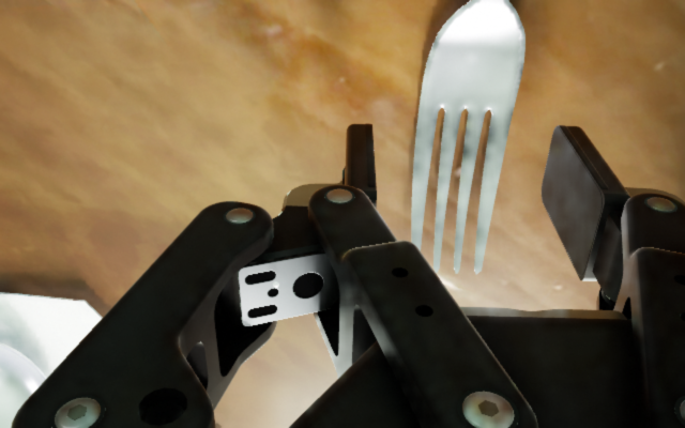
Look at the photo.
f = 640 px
Along the tool's pointing axis, how far past the tip is the silver fork seen at <491, 63>?
=> 0.014 metres
Is the gripper's aim off the silver fork seen at <491, 63> by no more than 0.036 metres?
a) Yes
b) No
=> a
Should the jaws be shifted right to match up with point <87, 51>?
a) Yes
b) No
=> b
How far is point <521, 227> in front of your fingers, counting only the gripper's forward direction?
=> 0.013 metres
What's the distance from the claw tips to point <672, 18>?
a) 0.065 metres
b) 0.036 metres
=> a
Point <87, 51> — how far ahead of the fingertips along the approach axis?
=> 0.017 metres
